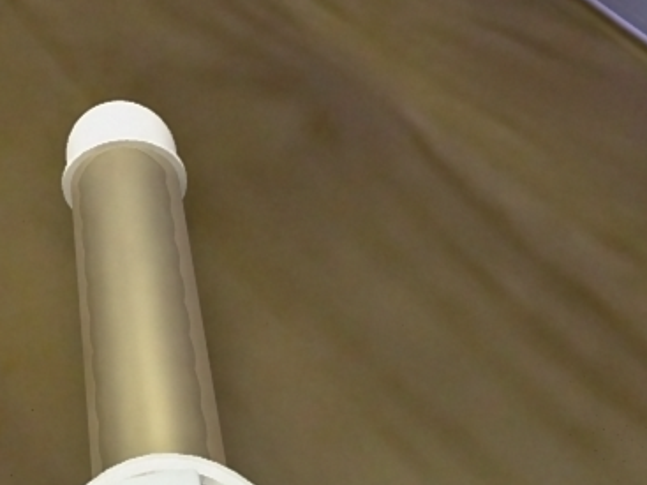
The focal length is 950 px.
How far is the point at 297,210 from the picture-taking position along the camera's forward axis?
0.799 feet

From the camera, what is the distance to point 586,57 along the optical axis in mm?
284

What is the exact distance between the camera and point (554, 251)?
0.237 metres

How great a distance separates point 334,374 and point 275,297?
2.6 cm

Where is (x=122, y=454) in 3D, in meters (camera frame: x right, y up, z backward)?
(-0.035, -0.037, -0.163)

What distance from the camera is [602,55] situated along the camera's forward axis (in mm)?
285

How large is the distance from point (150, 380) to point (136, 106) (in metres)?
0.079

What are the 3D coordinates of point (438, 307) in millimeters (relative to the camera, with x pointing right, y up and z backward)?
(27, -16, -225)

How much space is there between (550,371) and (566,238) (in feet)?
0.132

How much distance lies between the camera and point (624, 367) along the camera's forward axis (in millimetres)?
215

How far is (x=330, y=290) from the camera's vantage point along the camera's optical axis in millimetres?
227

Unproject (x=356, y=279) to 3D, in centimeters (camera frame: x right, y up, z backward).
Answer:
(0.8, -0.9, -23.0)

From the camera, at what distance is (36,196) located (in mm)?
244

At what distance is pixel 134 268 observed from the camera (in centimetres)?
18.9

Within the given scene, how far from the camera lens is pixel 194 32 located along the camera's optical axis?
0.943ft
